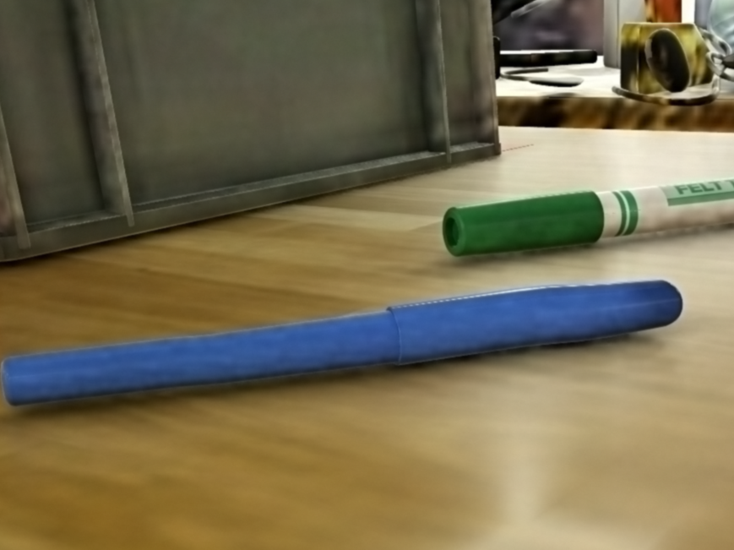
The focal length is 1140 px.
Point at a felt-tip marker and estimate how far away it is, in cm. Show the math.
Pixel: (644, 213)
Opposite edges: (715, 179), (720, 223)
Apparent span = √((720 − 715)² + (223 − 179)²) = 44 px
Real span ≈ 1.4 cm
Distance from the camera = focal length × real span ÷ apparent span = 1140 × 1.4 ÷ 44 = 36.3 cm
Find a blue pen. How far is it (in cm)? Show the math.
Pixel: (53, 370)
Opposite edges: (1, 384), (398, 336)
Apparent span = √((398 − 1)² + (384 − 336)²) = 400 px
Real span ≈ 7.5 cm
Distance from the camera = focal length × real span ÷ apparent span = 1140 × 7.5 ÷ 400 = 21.4 cm
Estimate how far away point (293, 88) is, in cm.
44.8
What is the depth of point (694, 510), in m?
0.16
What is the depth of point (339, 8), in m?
0.46
